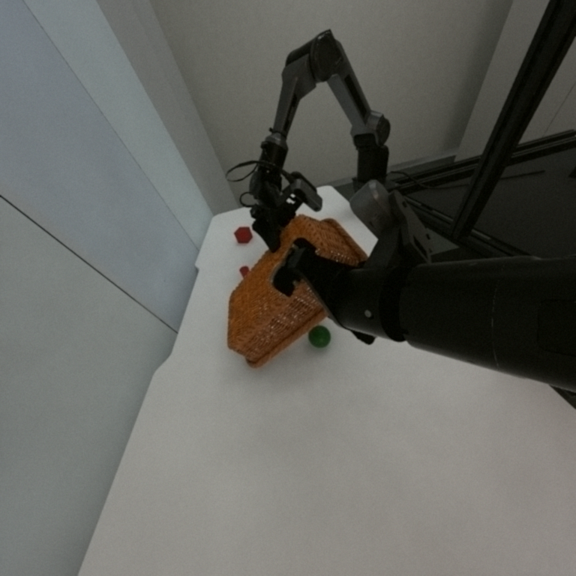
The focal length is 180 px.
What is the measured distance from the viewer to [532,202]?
0.471 metres

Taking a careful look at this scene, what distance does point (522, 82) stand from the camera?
27.5 cm

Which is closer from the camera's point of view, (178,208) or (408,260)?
(408,260)

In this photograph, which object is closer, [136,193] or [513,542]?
[513,542]

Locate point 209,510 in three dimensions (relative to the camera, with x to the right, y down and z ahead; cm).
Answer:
(-10.4, 29.4, 24.2)

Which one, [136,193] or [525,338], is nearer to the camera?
[525,338]

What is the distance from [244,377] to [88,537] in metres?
0.269

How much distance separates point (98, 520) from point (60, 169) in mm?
573

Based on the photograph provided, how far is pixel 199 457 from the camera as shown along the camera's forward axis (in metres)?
0.283

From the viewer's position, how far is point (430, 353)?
0.320 meters

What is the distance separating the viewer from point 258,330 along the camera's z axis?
28.7 cm

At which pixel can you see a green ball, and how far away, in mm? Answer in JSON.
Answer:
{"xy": [319, 335], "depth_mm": 339}

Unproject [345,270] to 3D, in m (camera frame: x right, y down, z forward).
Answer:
(0.053, -0.016, 0.169)

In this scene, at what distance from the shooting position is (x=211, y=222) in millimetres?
957

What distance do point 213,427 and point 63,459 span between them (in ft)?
0.609

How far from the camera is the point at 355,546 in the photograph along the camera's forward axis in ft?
0.662

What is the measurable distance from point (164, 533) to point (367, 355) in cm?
37.6

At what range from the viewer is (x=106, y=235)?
389 mm
